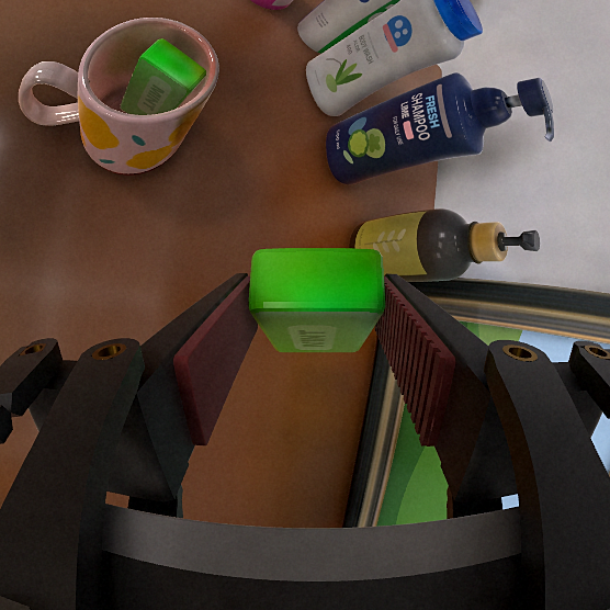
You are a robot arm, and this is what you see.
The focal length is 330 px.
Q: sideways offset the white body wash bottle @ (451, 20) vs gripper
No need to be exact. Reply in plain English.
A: To be in line with the white body wash bottle @ (451, 20), the fingertips should slide 0.11 metres right.
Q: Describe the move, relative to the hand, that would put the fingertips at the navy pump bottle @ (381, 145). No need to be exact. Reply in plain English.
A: For the jaws to reach the navy pump bottle @ (381, 145), they need to travel 0.06 metres right, 0.10 metres up and 0.21 metres forward.
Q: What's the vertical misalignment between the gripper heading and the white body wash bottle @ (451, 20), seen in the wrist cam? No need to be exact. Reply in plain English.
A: From the hand camera's perspective, the white body wash bottle @ (451, 20) is offset from the gripper centerline by 0.21 metres up.
